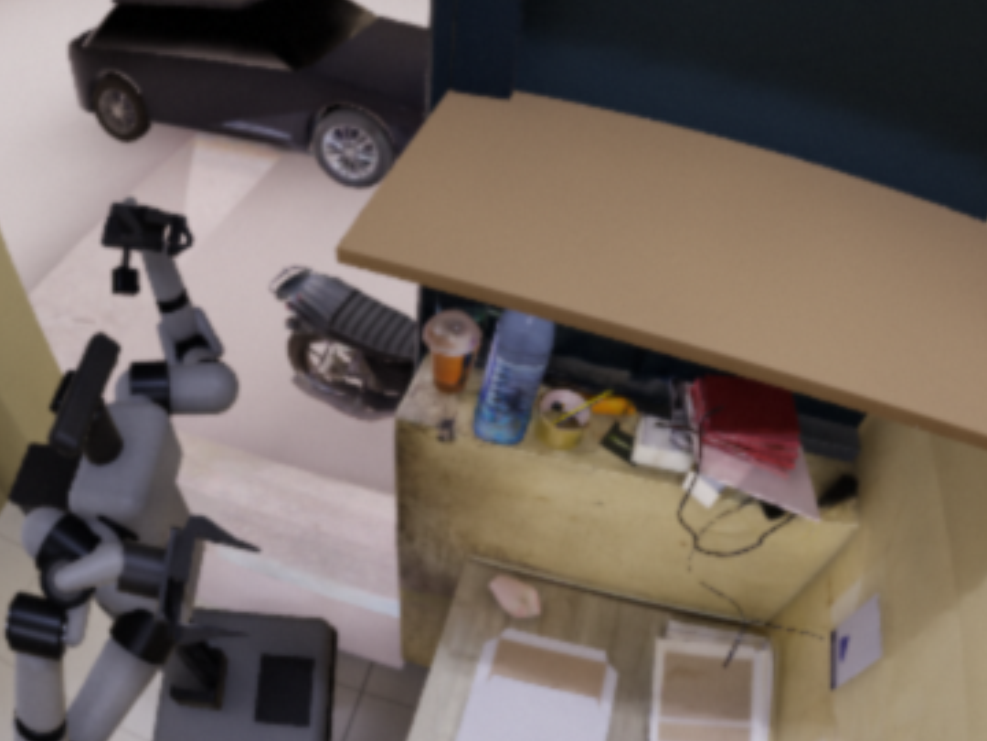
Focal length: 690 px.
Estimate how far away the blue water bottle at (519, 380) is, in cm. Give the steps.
Actual size ≈ 8.0 cm
Opposite edges: (485, 371), (540, 387)
Size in pixels = √((540 − 485)² + (387 − 371)²) = 57 px
Depth = focal length × actual size / size in pixels = 690 × 8.0 / 57 = 96.8 cm
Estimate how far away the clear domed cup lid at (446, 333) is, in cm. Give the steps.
Actual size ≈ 9.0 cm
Opposite edges: (422, 333), (481, 333)
Size in pixels = 481 − 422 = 59 px
Depth = focal length × actual size / size in pixels = 690 × 9.0 / 59 = 105.3 cm
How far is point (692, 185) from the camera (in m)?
0.72
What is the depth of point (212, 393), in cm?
100.4
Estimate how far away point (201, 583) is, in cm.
204.9
